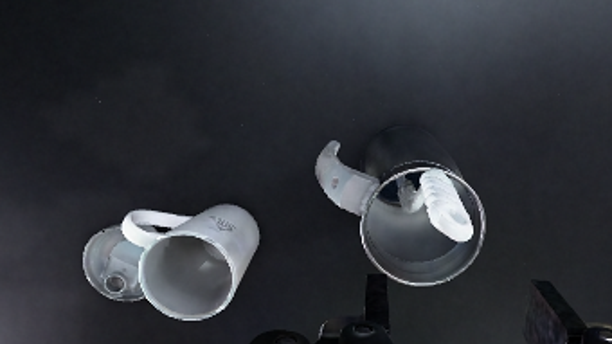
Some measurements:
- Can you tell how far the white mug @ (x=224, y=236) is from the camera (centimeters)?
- 47.5 centimeters
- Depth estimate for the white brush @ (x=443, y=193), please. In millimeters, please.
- 238 millimeters
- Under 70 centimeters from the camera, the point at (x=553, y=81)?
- yes
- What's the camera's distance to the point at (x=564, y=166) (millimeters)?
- 516 millimeters
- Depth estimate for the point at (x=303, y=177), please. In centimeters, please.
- 56.0 centimeters
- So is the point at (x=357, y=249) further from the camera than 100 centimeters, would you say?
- no
